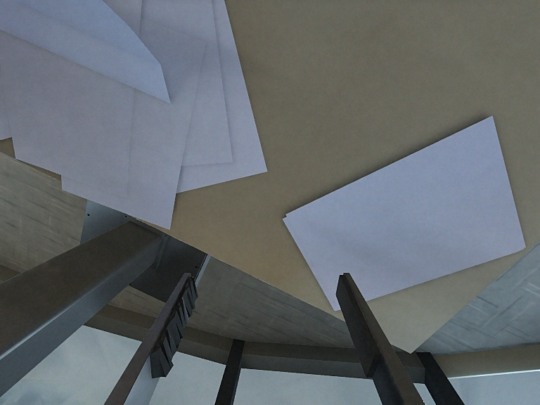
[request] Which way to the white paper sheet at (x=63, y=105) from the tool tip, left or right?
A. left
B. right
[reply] A
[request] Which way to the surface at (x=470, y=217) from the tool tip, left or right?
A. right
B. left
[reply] A
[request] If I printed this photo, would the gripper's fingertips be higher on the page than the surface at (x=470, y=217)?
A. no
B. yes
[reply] A
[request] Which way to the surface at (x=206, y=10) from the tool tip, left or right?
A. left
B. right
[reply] A
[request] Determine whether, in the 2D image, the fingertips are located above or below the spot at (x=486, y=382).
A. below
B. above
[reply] B
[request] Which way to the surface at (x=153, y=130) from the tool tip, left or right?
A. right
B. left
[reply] B
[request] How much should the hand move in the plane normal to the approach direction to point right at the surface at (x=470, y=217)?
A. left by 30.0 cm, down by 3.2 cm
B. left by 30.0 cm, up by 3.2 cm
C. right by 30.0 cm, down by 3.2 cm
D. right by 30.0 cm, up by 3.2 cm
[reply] C
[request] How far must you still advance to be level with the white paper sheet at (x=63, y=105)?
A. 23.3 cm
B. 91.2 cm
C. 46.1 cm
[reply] A
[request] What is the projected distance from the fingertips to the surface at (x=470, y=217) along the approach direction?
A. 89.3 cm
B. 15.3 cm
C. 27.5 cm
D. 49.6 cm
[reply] B
